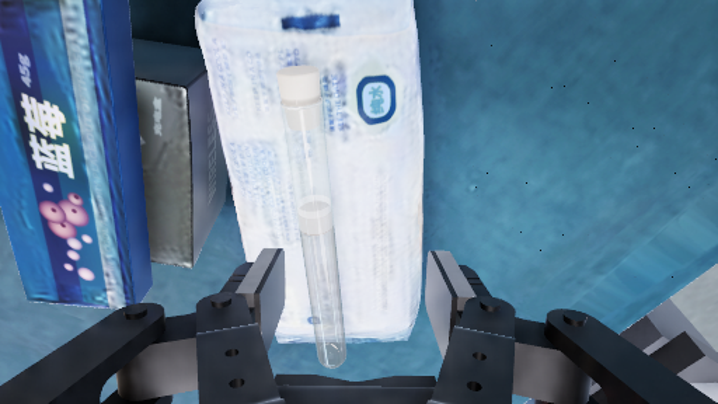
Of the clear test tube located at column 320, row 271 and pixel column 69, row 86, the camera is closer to pixel column 69, row 86.
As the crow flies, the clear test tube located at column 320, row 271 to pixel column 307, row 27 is 0.131m.
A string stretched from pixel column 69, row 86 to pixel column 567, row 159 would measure 0.291m.
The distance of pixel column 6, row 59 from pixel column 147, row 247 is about 0.109m.
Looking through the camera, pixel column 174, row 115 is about 0.210m away.
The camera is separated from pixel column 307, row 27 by 0.216m.
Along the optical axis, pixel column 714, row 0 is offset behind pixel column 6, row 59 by 0.082m.
